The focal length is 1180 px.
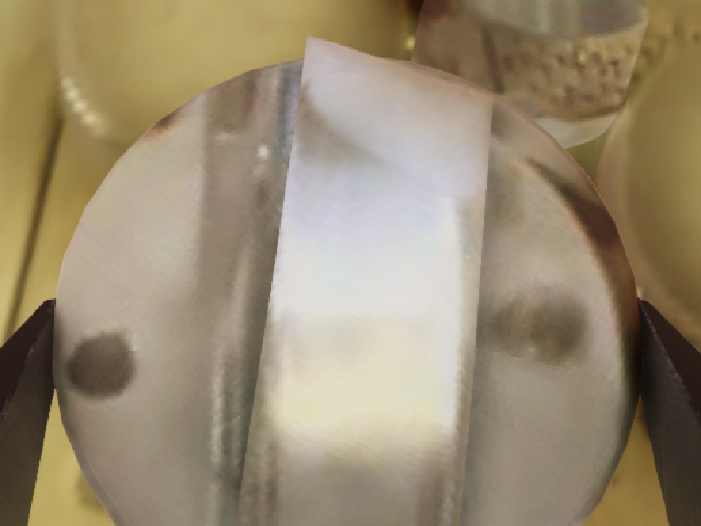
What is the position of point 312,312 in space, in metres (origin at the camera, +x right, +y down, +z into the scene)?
(-0.005, 0.006, 0.150)

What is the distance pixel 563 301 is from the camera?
0.547 ft

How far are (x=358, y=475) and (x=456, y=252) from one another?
0.031 m

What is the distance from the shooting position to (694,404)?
14.4 cm

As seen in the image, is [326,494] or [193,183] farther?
[193,183]

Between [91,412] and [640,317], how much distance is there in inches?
3.03

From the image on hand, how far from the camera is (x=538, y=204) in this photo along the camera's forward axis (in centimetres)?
17.1

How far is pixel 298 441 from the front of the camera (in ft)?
0.477

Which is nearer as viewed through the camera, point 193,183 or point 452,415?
point 452,415

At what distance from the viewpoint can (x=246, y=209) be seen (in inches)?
6.70

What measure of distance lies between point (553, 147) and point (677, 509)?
2.15 inches

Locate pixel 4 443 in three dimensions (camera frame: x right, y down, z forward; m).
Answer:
(-0.041, 0.022, 0.141)

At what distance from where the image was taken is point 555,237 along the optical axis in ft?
0.556

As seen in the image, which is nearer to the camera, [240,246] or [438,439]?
[438,439]

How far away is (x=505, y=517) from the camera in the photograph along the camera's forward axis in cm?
15.8

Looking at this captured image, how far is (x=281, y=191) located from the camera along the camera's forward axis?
0.171 meters
